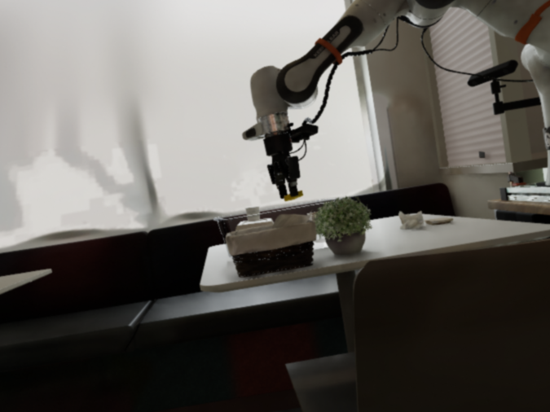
Operator: Answer this for the image: the lined dark basket located at (x=244, y=246) closer to the camera than the spot at (x=503, y=172)?
A) No
B) Yes
Robot: B) Yes
Operator: The spot at (x=310, y=335) or the spot at (x=42, y=247): which one is farther away from the camera?
A) the spot at (x=42, y=247)
B) the spot at (x=310, y=335)
Robot: A) the spot at (x=42, y=247)
Operator: How much farther from the camera is the spot at (x=530, y=10) than the spot at (x=354, y=405)?
A) 17.6 cm
B) 56.6 cm
C) 31.6 cm
Robot: A) 17.6 cm
Operator: What's the depth of the green potted plant located at (x=347, y=214) in this frame?
A) 207.4 cm
B) 100.0 cm
Robot: B) 100.0 cm
Operator: Is the camera closer to the spot at (x=539, y=346) than to the spot at (x=2, y=303)?
A) Yes
B) No
Robot: A) Yes
Operator: Between the lined dark basket located at (x=244, y=246) and the green potted plant located at (x=347, y=214), what's the distance?
A) 14.3 cm
B) 24.2 cm
Robot: B) 24.2 cm
